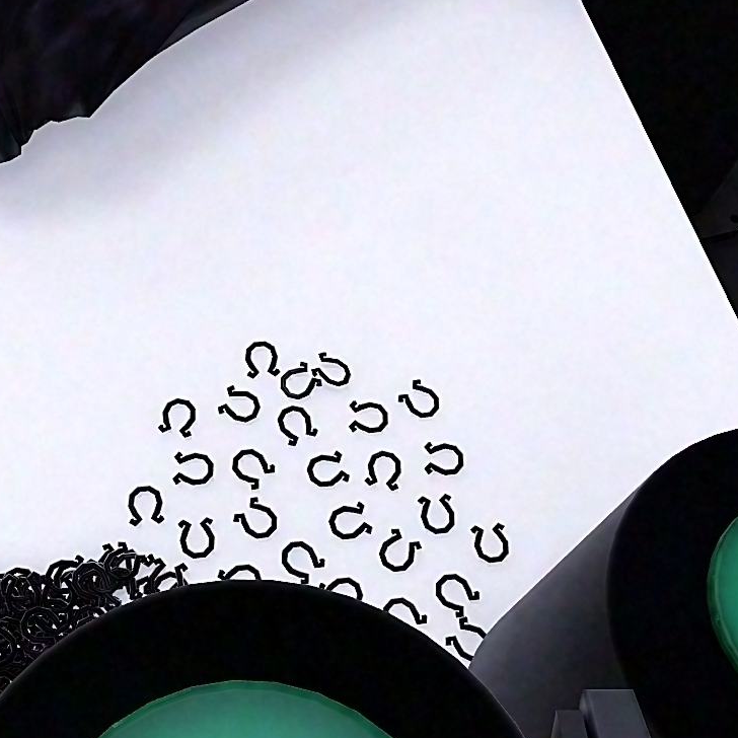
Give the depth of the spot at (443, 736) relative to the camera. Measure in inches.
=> 3.7
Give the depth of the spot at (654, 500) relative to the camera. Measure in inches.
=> 7.2
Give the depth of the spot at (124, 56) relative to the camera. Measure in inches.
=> 11.0
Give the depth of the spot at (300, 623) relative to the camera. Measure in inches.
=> 3.8
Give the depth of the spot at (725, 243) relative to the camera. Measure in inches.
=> 35.2
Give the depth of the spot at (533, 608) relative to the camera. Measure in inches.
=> 8.9
